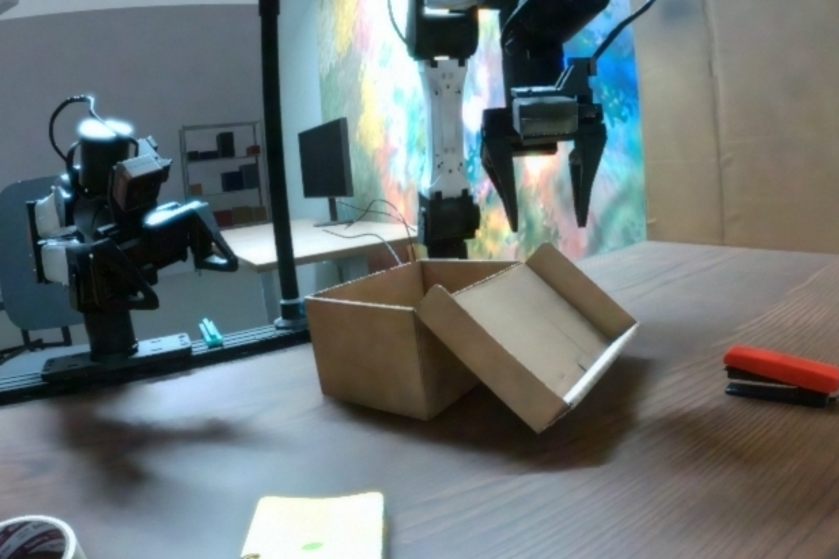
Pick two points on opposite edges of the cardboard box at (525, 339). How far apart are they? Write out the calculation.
Real size ≈ 32.4 cm
Edge pixels: (316, 369), (642, 323)
Size in the image = √((642 - 316)² + (369 - 323)²) = 329 px
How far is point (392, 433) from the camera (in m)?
0.402
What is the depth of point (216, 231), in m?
0.460
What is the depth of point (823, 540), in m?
0.208
